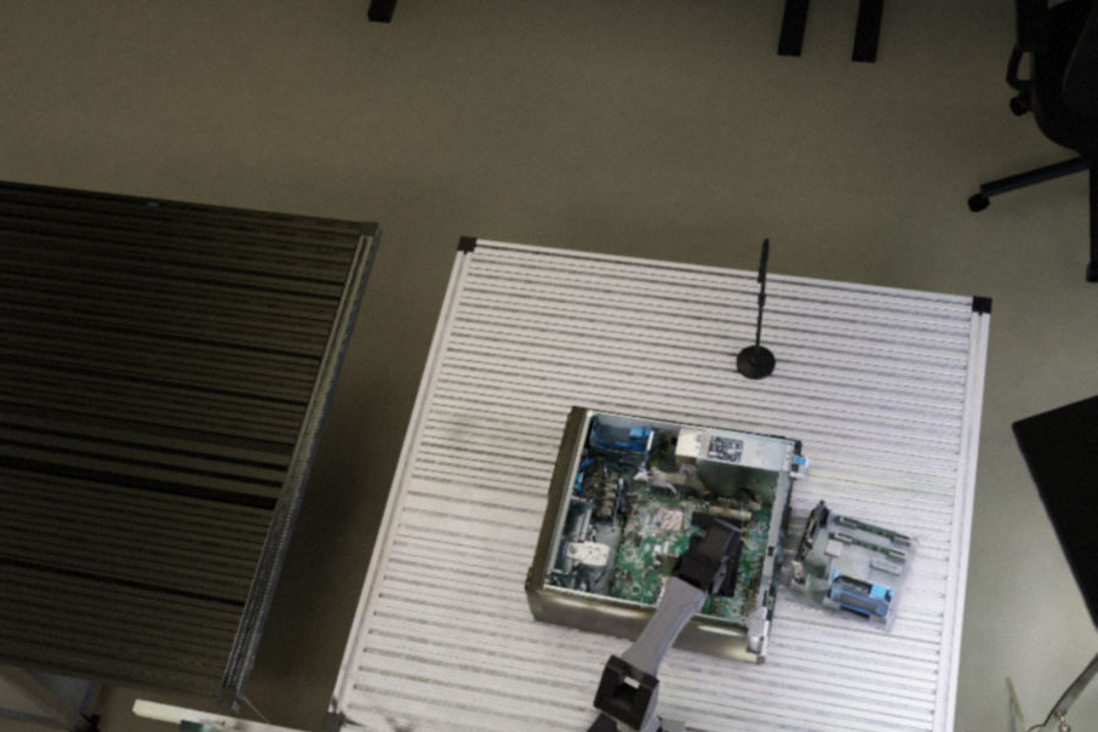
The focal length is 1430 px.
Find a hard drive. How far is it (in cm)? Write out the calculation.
Location: (855, 598)
Edges: (831, 585), (888, 604)
Size in the image = sqrt((888 - 831)**2 + (604 - 585)**2) = 60 px
Physical size ~ 10.9 cm
Distance from the camera = focal length * physical size / size in the image = 1430 * 10.9 / 60 = 259.8 cm
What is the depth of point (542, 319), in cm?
322.6
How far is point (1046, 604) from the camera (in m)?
3.484
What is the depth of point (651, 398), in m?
3.102
